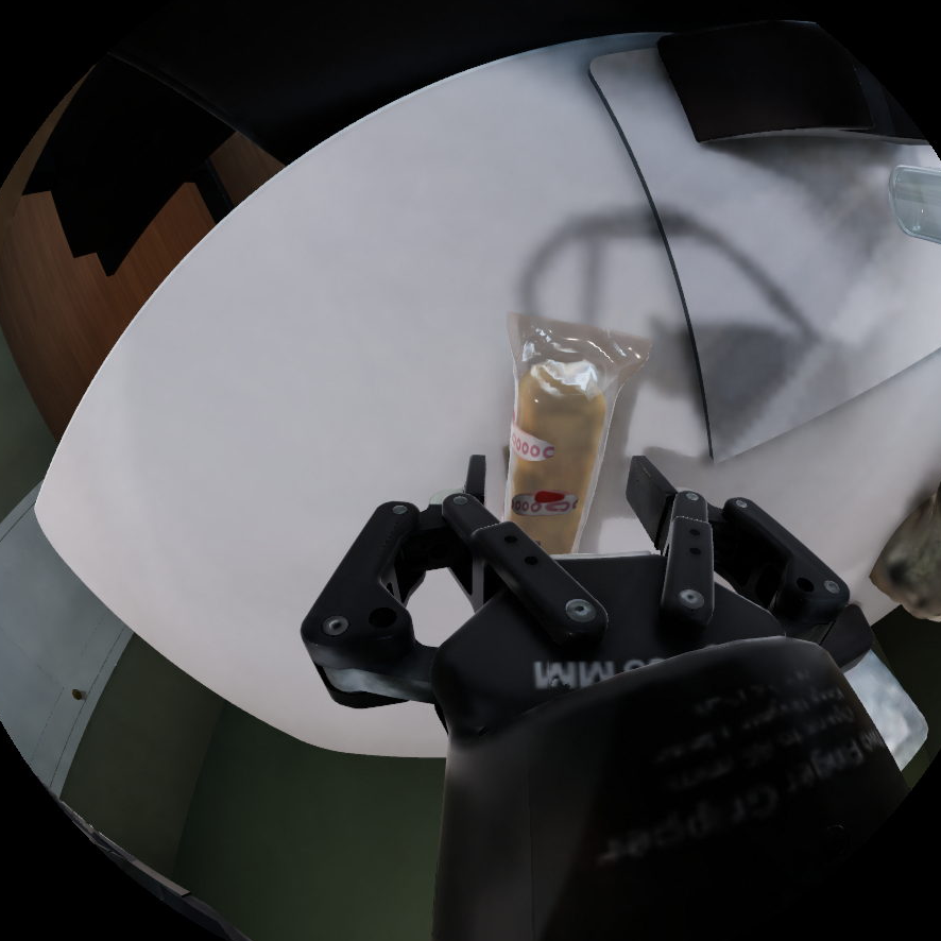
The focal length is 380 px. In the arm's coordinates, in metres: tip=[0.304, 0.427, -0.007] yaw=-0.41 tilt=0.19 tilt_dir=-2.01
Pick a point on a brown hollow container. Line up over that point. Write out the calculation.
Brown hollow container: pixel (889, 565)
Spot straight below the gripper: (553, 454)
Offset right in the image ≈ 0.404 m
Offset up in the image ≈ -0.123 m
Image right, in the arm's axes = (cos(yaw), sin(yaw)) = (cos(-0.41), sin(-0.41)) = (0.917, -0.399)
Image up, in the arm's axes = (-sin(yaw), cos(yaw)) = (0.399, 0.917)
Move = offset right × image right + offset up × image up = 0.404 × (0.917, -0.399) + (-0.123) × (0.399, 0.917) = (0.321, -0.274) m
New position = tip + move = (0.304, 0.427) + (0.321, -0.274) = (0.625, 0.153) m
Length of the move = √(0.321² + (-0.274)²) = 0.422 m
Lined up to begin with (within 0.02 m)? 0.422 ≥ 0.02, so no
